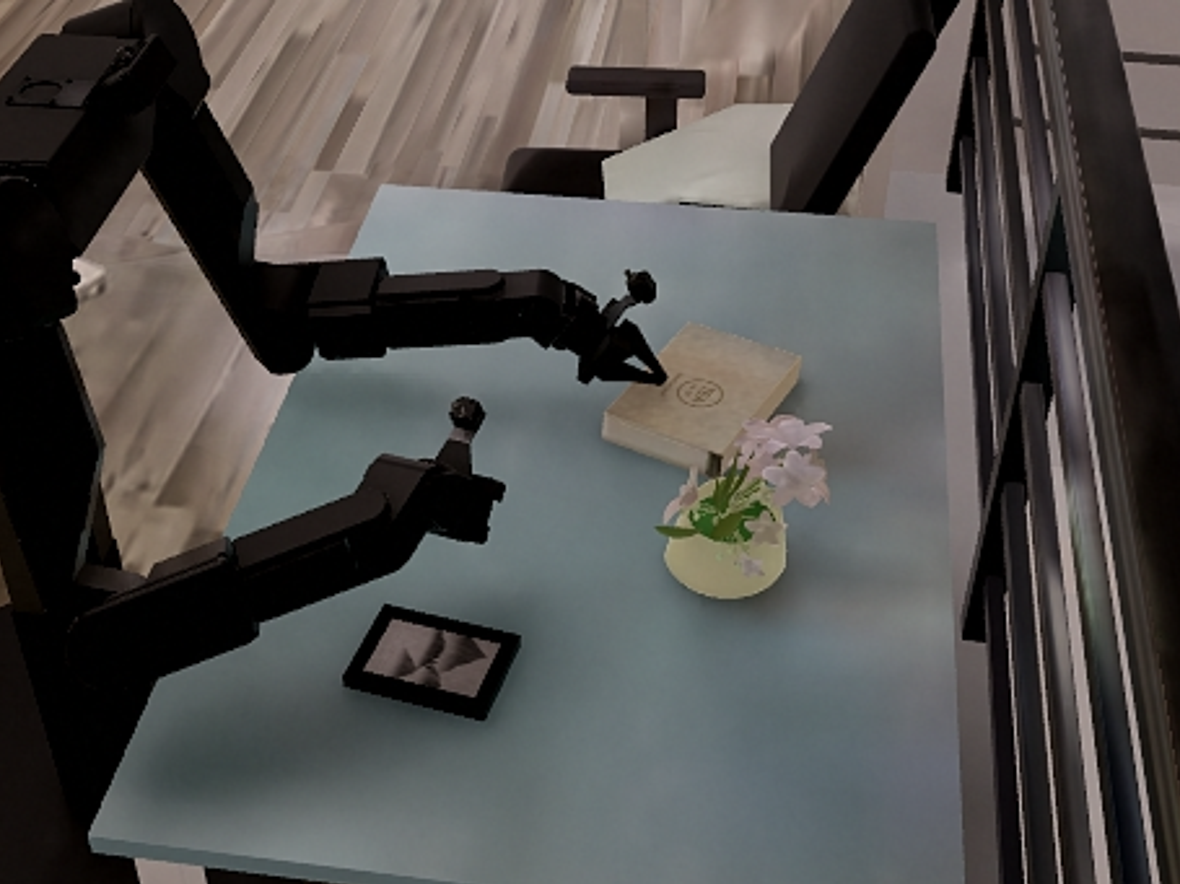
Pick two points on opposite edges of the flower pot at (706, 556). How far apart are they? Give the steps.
True size ≈ 21.2 cm
Edge pixels: (691, 588), (802, 420)
Size in the image = √((802 − 691)² + (588 − 420)²) = 201 px
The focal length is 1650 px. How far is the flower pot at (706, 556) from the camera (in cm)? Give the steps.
Depth = focal length × true size ÷ size in the image = 1650 × 21.2 ÷ 201 = 174.0 cm
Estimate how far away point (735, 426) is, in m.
1.911
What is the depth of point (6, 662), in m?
2.388
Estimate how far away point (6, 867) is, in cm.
210.6
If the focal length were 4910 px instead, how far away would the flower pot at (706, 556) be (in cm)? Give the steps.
Depth = focal length × true size ÷ size in the image = 4910 × 21.2 ÷ 201 = 517.9 cm
